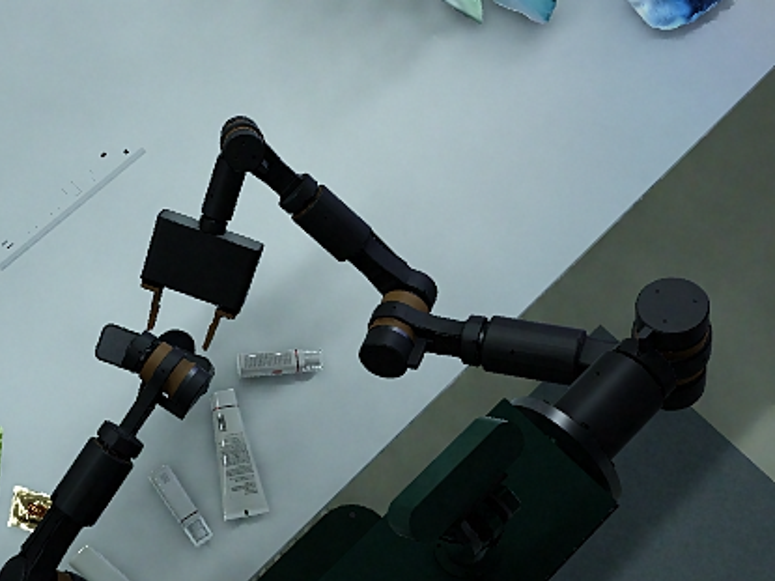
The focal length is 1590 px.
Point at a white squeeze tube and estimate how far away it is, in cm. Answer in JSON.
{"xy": [230, 453], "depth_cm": 219.0}
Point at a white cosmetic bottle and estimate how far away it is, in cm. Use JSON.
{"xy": [269, 361], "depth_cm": 224.0}
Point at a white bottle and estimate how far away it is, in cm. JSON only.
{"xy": [178, 509], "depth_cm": 215.3}
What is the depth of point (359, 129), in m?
2.421
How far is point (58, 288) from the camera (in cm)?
228.5
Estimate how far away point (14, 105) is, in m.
2.385
